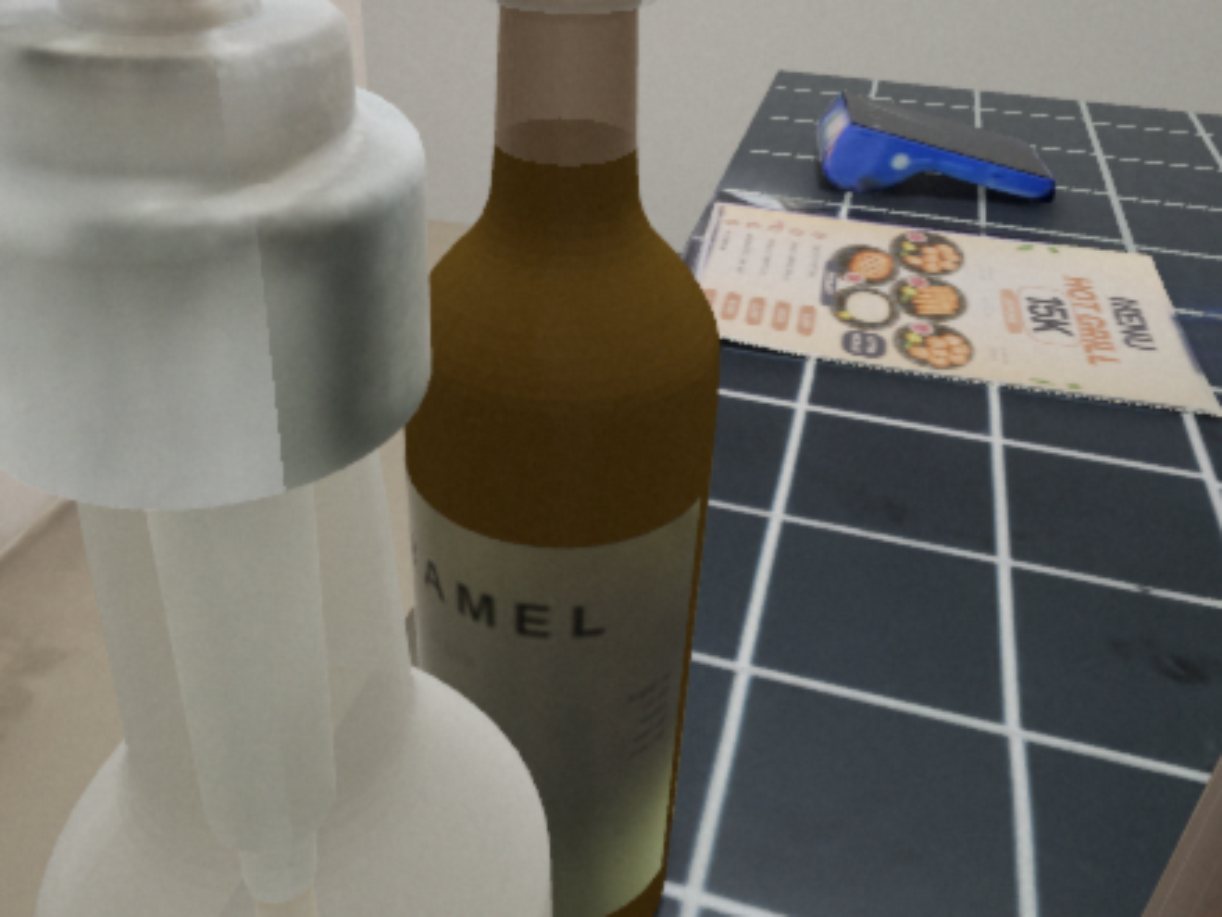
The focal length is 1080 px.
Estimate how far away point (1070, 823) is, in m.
0.358
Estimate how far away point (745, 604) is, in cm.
44.5
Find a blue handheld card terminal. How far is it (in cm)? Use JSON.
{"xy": [862, 137], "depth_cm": 81.8}
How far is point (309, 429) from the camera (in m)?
0.094
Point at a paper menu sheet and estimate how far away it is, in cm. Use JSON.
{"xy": [776, 265], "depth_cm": 72.1}
